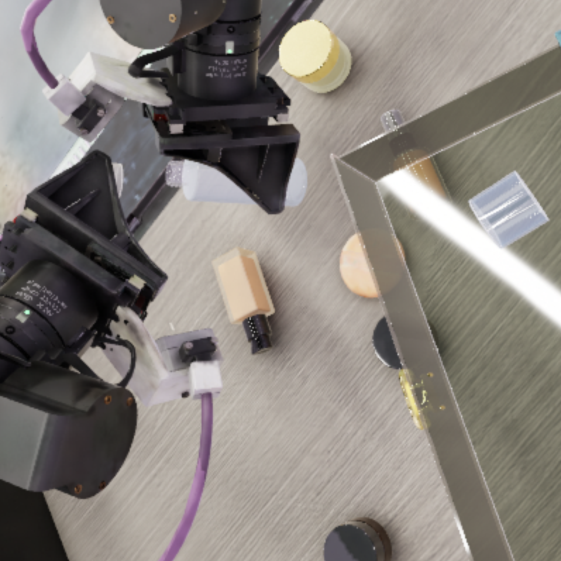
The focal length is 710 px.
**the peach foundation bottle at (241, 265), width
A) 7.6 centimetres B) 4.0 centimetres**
B

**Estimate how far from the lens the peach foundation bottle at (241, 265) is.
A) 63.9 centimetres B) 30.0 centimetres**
A

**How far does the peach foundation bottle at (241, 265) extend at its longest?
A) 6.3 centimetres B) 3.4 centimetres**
A

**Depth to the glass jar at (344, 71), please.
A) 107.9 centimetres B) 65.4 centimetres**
B

